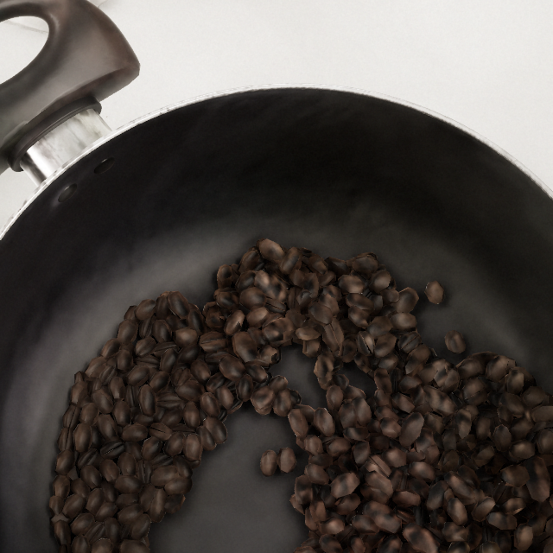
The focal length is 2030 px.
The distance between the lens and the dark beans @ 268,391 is 79.1 cm.
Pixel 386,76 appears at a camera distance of 84.2 cm.
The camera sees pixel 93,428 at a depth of 78.9 cm.
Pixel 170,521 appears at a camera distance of 78.4 cm.
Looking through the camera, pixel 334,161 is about 78.6 cm away.
